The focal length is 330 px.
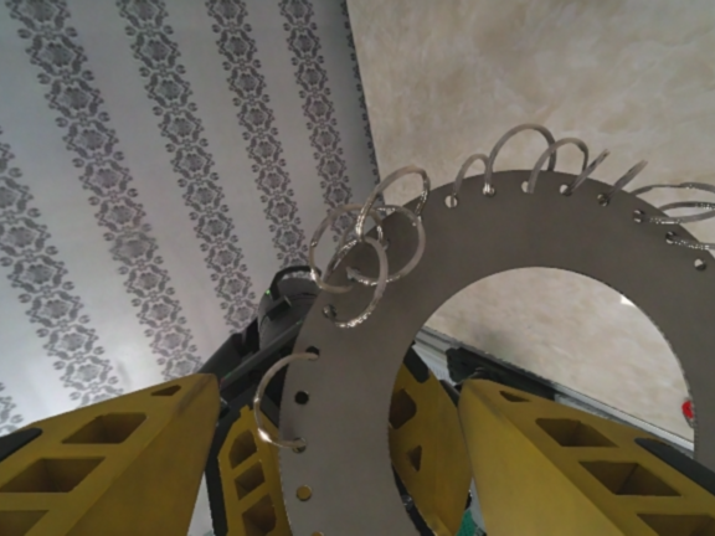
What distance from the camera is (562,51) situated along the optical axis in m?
0.35

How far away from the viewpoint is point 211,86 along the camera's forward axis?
0.58 m

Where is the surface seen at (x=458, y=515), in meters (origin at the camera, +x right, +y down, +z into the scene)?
(0.027, 0.066, 0.091)

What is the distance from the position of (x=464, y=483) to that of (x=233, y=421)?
8.1 centimetres

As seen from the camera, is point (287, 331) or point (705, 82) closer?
point (287, 331)

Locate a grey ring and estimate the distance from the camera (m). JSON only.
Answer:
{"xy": [559, 221], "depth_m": 0.096}

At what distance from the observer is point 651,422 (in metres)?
0.40

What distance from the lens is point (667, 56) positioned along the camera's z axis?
11.49 inches

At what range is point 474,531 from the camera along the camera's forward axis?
80.9 centimetres

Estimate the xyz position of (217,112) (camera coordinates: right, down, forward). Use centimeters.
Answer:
(-25.3, -27.9, 58.6)

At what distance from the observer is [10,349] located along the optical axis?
1.585ft

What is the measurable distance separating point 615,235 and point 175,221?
0.63 meters

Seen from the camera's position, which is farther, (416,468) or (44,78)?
(44,78)

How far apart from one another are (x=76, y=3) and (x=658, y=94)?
734 mm

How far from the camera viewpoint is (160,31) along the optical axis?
0.53 meters

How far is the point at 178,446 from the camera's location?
67 millimetres

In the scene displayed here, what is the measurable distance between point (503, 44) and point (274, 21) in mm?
435

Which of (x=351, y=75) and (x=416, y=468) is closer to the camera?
(x=416, y=468)
